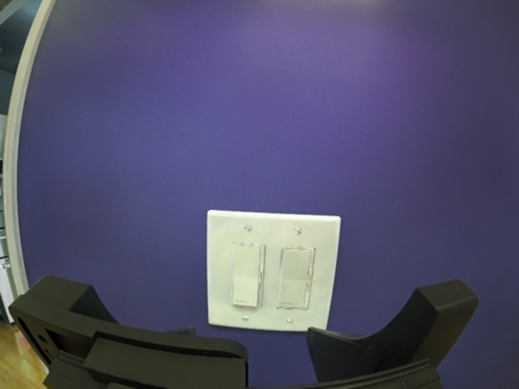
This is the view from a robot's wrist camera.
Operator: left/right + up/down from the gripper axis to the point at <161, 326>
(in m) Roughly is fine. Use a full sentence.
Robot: It's 0.11 metres to the left and 0.09 metres down in the gripper's frame.
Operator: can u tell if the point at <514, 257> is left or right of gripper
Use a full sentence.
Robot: From the hand's current position, the point at <514, 257> is to the right.
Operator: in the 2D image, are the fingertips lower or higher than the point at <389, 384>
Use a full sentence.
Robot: In the 2D image, the fingertips appear higher than the point at <389, 384>.
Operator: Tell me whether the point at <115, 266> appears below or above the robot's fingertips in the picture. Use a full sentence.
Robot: In the picture, the point at <115, 266> is above the robot's fingertips.
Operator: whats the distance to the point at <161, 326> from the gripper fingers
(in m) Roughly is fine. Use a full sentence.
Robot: The gap from the gripper tips to the point at <161, 326> is around 0.17 metres.
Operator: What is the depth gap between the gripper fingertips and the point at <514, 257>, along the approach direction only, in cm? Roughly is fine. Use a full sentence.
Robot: The along-axis distance from the fingertips to the point at <514, 257> works out to 4 centimetres.
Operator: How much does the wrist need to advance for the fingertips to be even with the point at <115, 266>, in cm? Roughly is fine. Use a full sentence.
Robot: Looking down the gripper's axis, the fingertips are behind the point at <115, 266> by 11 centimetres.
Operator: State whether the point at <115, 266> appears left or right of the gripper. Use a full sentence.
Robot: To center on the point at <115, 266>, the arm must translate left.
